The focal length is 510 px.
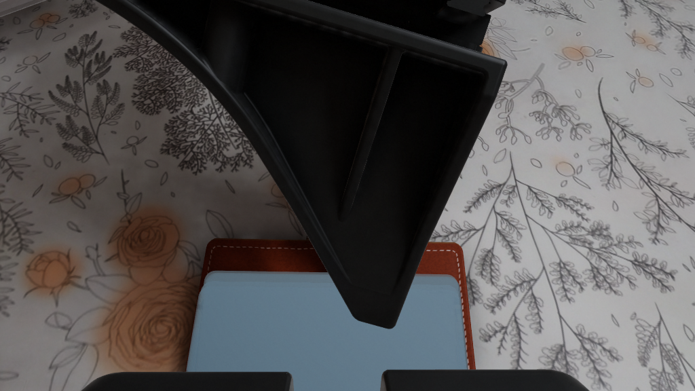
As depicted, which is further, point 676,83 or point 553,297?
point 676,83

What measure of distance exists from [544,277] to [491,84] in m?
0.126

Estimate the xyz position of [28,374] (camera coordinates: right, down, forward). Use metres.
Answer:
(-0.116, 0.065, 0.184)

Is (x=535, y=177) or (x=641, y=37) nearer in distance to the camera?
(x=535, y=177)

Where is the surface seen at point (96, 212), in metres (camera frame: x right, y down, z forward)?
(-0.112, 0.008, 0.228)

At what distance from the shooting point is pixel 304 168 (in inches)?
5.25

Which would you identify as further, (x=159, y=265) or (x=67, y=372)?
(x=159, y=265)

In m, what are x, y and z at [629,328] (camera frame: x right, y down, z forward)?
(0.109, 0.051, 0.196)

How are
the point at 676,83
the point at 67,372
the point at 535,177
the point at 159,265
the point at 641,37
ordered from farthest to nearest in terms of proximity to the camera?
the point at 641,37 > the point at 676,83 > the point at 535,177 > the point at 159,265 > the point at 67,372

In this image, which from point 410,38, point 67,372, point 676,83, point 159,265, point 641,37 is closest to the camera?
point 410,38

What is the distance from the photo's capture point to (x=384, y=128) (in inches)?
5.11

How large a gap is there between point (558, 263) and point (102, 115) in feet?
0.769

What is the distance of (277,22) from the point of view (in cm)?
12.4

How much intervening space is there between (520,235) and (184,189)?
0.502 ft

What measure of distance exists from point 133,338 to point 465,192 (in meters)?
0.153

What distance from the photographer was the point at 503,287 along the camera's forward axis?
0.207 m

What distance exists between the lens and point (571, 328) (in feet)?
0.643

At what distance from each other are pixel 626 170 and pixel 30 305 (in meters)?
0.269

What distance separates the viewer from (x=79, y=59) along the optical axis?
294mm

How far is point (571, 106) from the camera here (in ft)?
0.894

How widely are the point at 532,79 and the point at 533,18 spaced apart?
0.061 metres

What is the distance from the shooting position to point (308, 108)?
0.129 meters

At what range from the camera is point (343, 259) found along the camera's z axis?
140mm
